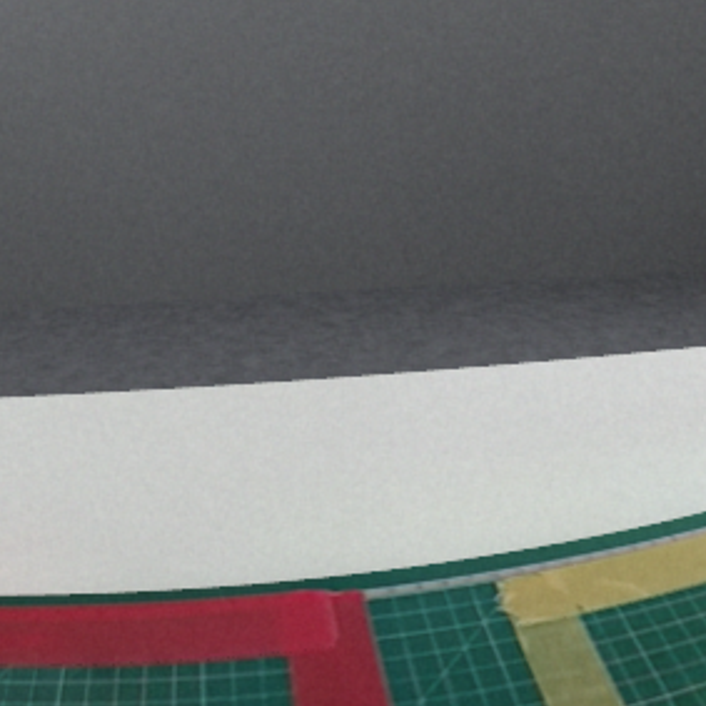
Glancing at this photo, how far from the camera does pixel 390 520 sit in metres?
0.311

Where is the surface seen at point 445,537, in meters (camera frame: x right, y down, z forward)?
(0.038, 0.077, 0.300)

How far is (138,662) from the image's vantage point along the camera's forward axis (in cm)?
23.5

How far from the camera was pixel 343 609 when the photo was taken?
0.260 metres

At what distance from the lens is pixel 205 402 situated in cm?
39.9

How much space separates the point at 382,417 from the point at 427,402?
0.093 ft

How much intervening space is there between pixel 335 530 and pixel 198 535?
0.058 meters

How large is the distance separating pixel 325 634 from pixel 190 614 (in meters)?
0.050

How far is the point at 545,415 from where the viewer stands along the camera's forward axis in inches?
15.03

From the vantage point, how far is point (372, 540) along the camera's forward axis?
300mm

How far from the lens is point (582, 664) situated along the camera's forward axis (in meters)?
0.231

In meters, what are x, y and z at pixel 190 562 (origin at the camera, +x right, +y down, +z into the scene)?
(-0.065, 0.085, 0.287)

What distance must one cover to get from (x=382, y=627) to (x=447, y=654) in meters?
0.026

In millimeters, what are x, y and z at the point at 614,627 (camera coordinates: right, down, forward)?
(94, 100, 245)

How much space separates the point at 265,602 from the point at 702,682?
15.9cm

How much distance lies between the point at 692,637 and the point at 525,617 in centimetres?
6.3

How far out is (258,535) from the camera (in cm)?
30.3

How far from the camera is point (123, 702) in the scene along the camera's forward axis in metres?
0.220
